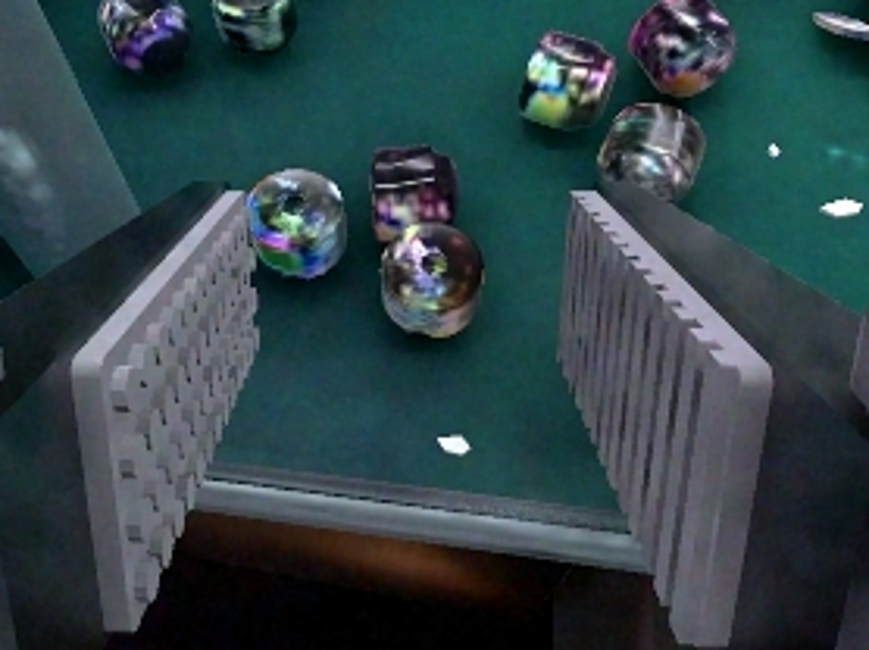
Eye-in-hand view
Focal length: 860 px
Input: How wide is the small shiny cylinder near <442, 276> from the gripper's point of view? Tell me briefly.
Output: 1.9 cm
Input: What's the distance from my viewpoint to the small shiny cylinder near <442, 276>? Tell me briefly.
Output: 15.6 cm or so.
